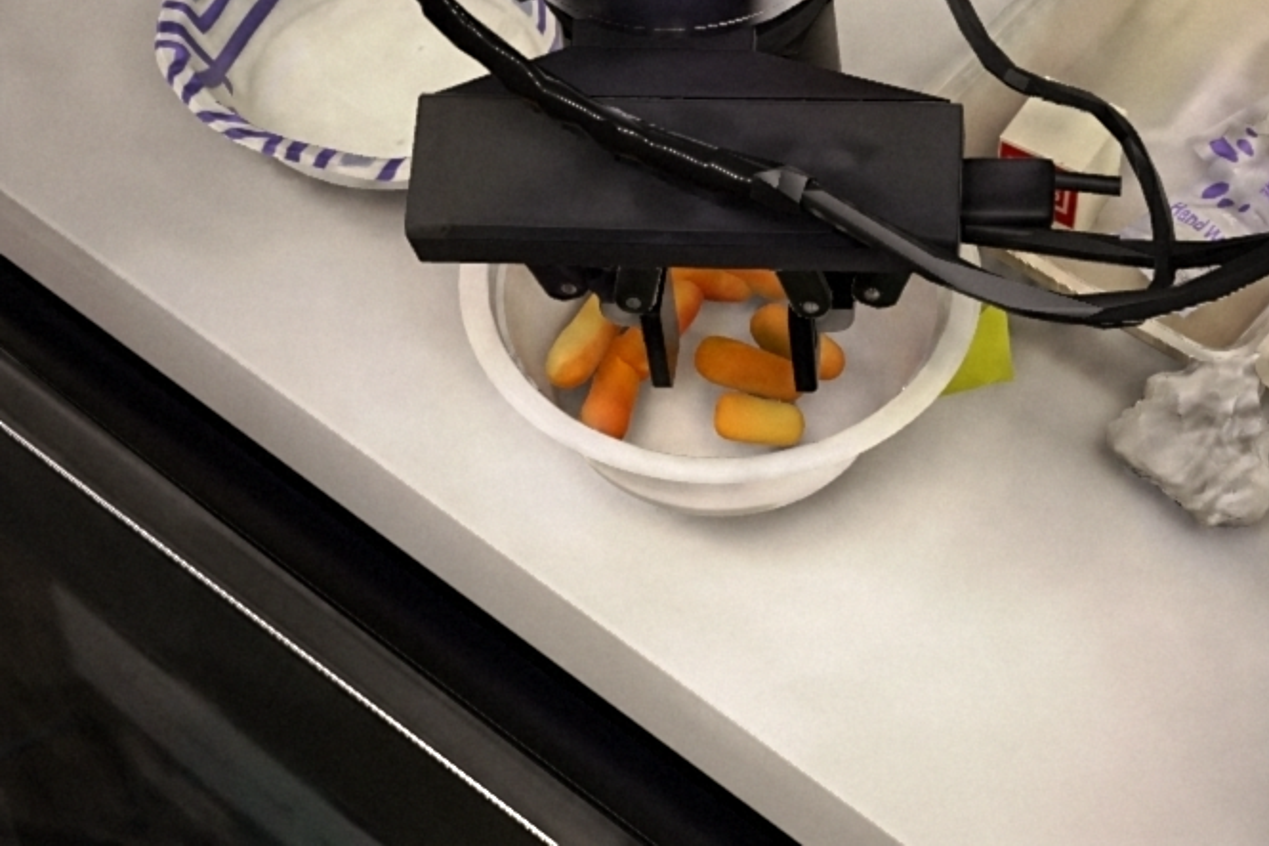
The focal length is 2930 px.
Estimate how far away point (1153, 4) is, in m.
1.037
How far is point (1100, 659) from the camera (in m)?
0.857
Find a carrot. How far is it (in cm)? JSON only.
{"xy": [563, 365], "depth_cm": 89.3}
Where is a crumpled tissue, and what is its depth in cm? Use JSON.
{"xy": [1208, 430], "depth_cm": 88.4}
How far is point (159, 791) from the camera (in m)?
1.126
